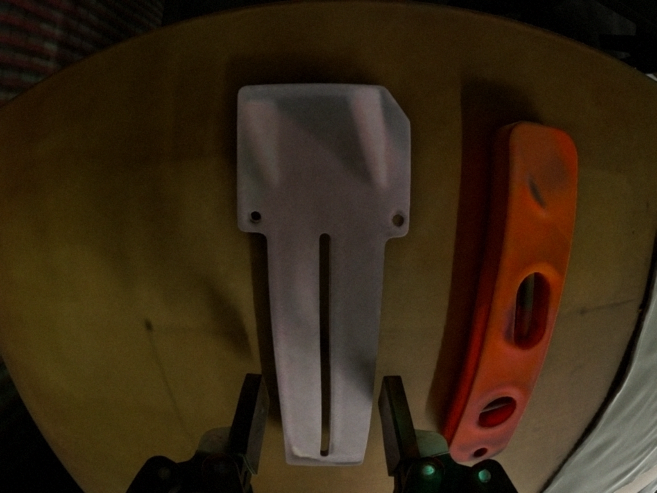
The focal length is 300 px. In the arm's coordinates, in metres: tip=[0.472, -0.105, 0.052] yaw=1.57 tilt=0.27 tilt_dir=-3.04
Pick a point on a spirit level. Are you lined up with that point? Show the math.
Spirit level: at (544, 184)
Where the gripper would land: (324, 369)
Error right in the picture ≈ 0.084 m
Error up in the picture ≈ 0.086 m
Picture right, in the arm's axes = (cos(yaw), sin(yaw)) = (cos(1.57), sin(1.57)) = (0.001, 1.000)
Picture up, in the arm's axes = (-sin(yaw), cos(yaw)) = (-1.000, 0.001)
Move = error right × picture right + error up × picture up = 0.084 × (0.001, 1.000) + 0.086 × (-1.000, 0.001) = (-0.086, 0.084) m
Target = tip + move = (0.472, -0.105) + (-0.086, 0.084) = (0.386, -0.021) m
Length of the move = √((-0.086)² + 0.084²) = 0.120 m
Lined up (within 0.02 m)? 0.120 ≥ 0.02, so no
